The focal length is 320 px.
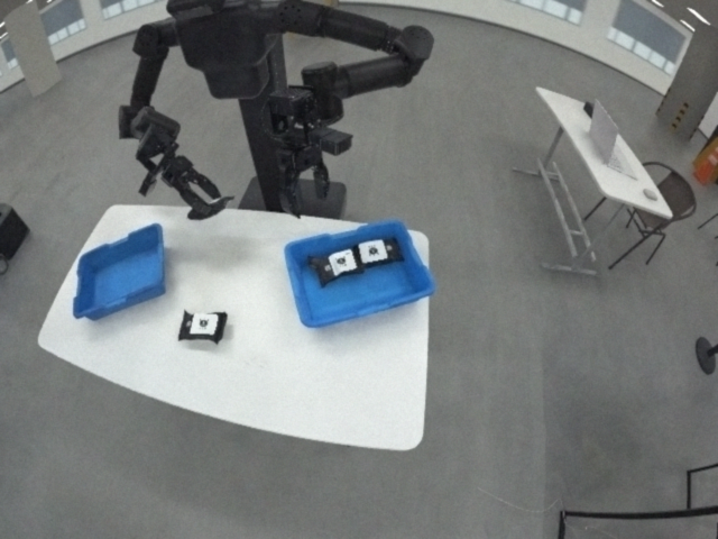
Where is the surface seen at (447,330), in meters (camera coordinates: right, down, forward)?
(0.446, 0.310, 1.566)

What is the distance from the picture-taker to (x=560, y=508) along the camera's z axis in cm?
102.2

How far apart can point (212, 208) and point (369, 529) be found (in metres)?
1.33

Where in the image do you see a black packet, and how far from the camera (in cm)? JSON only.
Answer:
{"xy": [376, 257], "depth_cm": 82.2}

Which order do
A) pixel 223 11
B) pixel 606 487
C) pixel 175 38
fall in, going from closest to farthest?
pixel 223 11 < pixel 175 38 < pixel 606 487

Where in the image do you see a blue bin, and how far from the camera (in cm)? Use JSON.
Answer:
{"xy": [111, 275], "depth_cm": 79.3}

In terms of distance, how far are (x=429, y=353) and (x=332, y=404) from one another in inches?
37.23

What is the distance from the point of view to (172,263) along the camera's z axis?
32.75 inches

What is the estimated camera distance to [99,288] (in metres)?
0.77

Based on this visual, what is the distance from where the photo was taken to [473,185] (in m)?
2.21

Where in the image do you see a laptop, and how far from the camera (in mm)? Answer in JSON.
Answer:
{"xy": [607, 145], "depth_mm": 1255}

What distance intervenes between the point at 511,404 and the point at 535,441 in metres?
0.24

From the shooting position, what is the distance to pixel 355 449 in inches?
48.46

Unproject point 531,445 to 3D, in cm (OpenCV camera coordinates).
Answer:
(82.2, 83.8, 122.2)

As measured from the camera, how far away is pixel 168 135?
690 millimetres

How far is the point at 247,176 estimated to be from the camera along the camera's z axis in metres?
2.18

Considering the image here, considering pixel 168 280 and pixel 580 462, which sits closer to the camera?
pixel 168 280

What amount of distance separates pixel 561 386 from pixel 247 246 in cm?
162.6

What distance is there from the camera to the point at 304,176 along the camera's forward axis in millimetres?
2187

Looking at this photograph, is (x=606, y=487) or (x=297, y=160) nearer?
(x=297, y=160)
